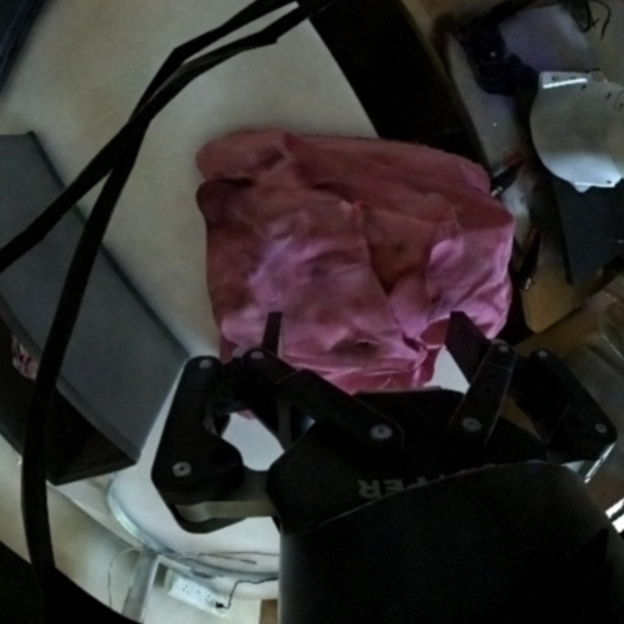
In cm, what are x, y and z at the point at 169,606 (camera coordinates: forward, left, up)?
(49.5, 33.6, -69.8)

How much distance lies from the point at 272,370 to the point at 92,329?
175 mm

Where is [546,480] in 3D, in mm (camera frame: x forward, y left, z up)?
(38, -37, -27)

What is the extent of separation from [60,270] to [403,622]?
10.61 inches

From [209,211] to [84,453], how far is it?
0.261 metres

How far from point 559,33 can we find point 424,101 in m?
0.750

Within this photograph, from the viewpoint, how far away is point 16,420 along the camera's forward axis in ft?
0.672

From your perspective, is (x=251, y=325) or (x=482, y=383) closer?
(x=482, y=383)

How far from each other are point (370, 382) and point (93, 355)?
0.647ft

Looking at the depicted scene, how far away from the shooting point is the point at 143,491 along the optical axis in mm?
403

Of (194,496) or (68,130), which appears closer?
(194,496)

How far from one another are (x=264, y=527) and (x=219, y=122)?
533 mm

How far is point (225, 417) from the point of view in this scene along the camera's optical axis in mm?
118

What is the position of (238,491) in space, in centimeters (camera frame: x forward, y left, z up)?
(7.4, 1.9, -4.6)

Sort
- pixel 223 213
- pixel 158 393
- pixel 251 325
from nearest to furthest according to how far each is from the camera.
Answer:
1. pixel 223 213
2. pixel 251 325
3. pixel 158 393

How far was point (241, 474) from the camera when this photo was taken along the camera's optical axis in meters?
0.074

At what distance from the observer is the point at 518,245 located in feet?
1.424

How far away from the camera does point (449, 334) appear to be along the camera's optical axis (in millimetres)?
162

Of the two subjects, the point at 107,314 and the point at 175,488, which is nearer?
the point at 175,488

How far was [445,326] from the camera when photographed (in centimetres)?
19.6

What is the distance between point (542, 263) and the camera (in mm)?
446

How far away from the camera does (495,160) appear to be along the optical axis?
1.244 feet

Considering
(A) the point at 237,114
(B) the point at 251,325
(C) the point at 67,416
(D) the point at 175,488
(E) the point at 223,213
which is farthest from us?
(C) the point at 67,416
